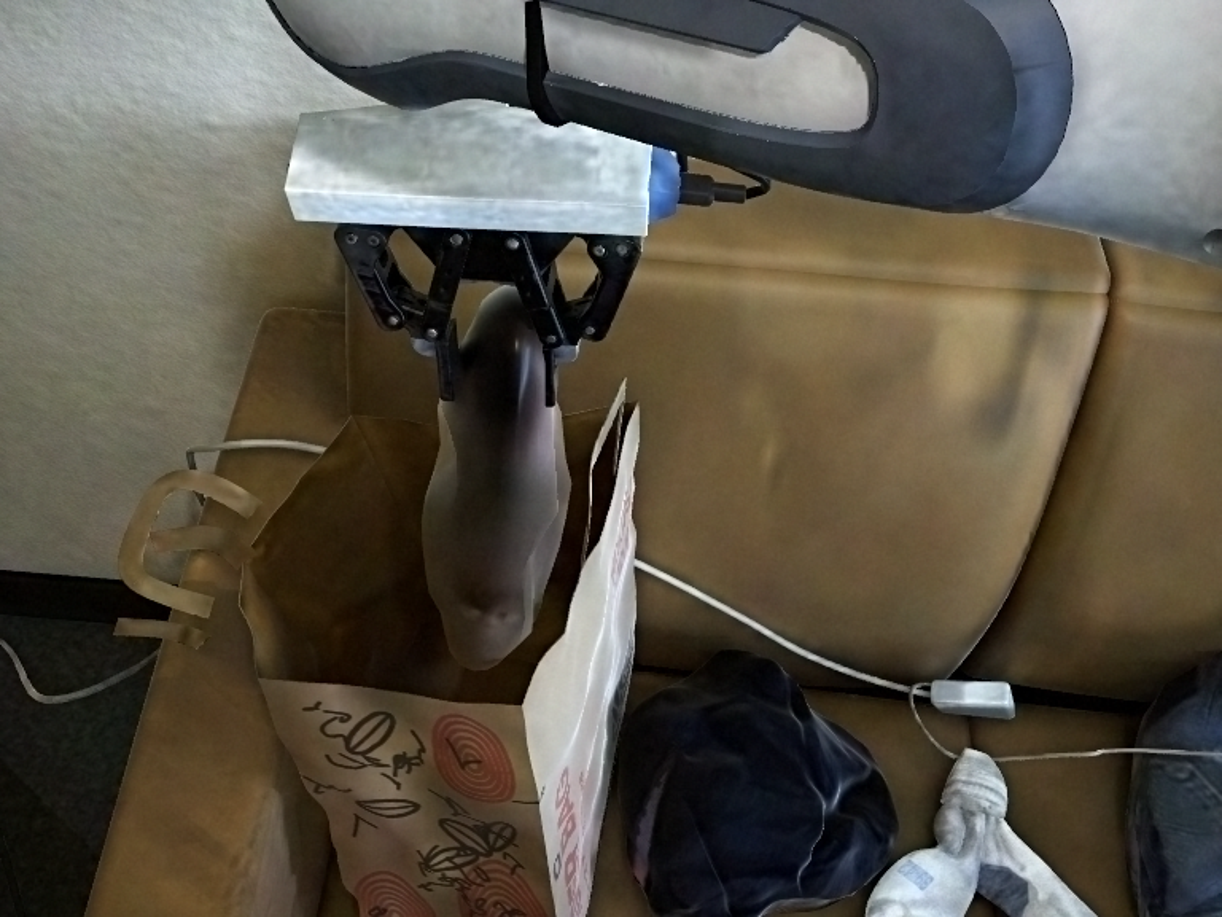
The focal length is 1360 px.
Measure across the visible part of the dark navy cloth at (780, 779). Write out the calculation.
Real span ~ 23.6 cm
Edges: (619, 794), (879, 770)
Apparent span = sqrt((879 - 619)**2 + (794 - 770)**2) = 261 px
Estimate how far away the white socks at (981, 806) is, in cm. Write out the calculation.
Real span ~ 13.0 cm
Edges: (981, 751), (981, 894)
Apparent span = 894 - 751 = 143 px
Distance = focal length * real span / apparent span = 1360 * 13.0 / 143 = 123.6 cm
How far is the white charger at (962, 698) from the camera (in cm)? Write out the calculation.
Real span ~ 7.7 cm
Edges: (929, 698), (1013, 700)
Apparent span = sqrt((1013 - 929)**2 + (700 - 698)**2) = 84 px
Distance = focal length * real span / apparent span = 1360 * 7.7 / 84 = 124.7 cm
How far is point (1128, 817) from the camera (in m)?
1.208
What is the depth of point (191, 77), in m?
1.073
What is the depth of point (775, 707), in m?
1.156
